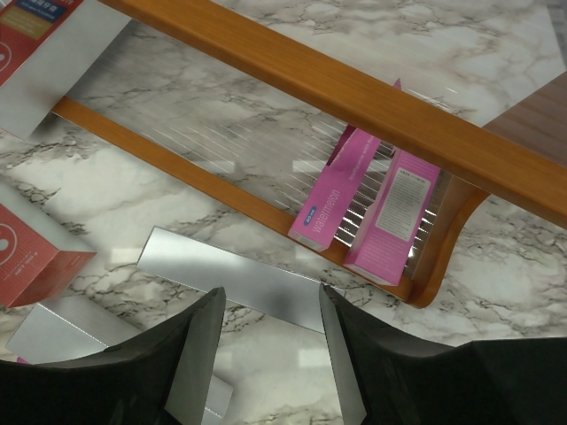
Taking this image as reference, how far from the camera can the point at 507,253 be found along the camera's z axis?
0.252 m

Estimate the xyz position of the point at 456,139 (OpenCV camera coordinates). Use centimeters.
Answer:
(7.0, -3.0, 9.7)

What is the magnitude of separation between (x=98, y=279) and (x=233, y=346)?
14.5 centimetres

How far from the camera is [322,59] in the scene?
0.103 m

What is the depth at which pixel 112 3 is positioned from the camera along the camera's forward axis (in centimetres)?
11.2

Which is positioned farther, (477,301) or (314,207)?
(477,301)

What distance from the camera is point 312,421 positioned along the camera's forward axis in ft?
0.698

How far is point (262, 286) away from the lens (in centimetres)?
19.4

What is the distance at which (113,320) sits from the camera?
216mm

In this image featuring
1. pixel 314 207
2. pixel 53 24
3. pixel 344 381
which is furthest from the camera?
pixel 53 24

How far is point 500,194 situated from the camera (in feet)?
0.325

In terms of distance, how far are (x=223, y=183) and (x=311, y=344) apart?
17.4 cm

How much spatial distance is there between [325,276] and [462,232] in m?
0.154

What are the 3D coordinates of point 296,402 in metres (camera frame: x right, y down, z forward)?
(0.012, 0.170, 0.216)

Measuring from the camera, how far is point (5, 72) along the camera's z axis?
202 millimetres

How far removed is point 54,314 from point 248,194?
0.582 ft
